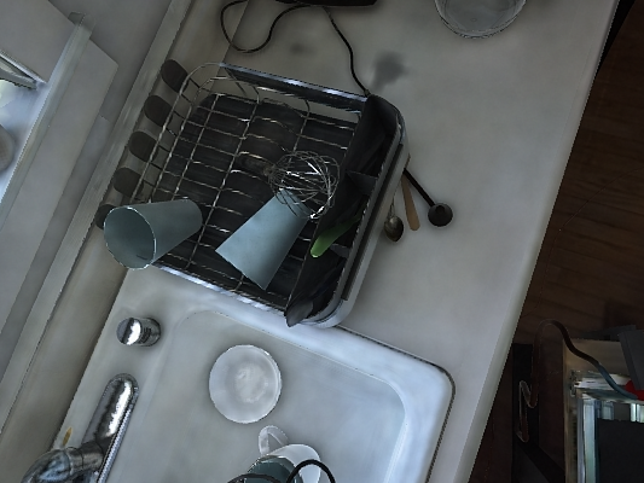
(1) is the camera less than 60 centimetres away from the white dish seen at 245,382
Solution: No.
(2) is the camera less than 100 centimetres away from the green utensil seen at 328,240
Solution: Yes.
(3) is the camera less than 200 centimetres away from the point at 122,179
Solution: Yes.
(4) is the camera less than 30 centimetres away from the cup seen at 151,223
Solution: No.
